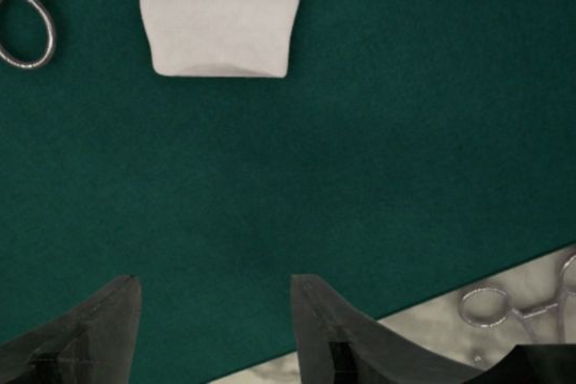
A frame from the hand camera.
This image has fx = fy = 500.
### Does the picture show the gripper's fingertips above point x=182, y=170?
No

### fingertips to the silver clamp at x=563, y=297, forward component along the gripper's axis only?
About 0.034 m

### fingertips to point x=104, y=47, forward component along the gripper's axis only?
About 0.075 m

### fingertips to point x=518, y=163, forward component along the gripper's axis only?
About 0.057 m

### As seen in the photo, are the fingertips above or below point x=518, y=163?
Below

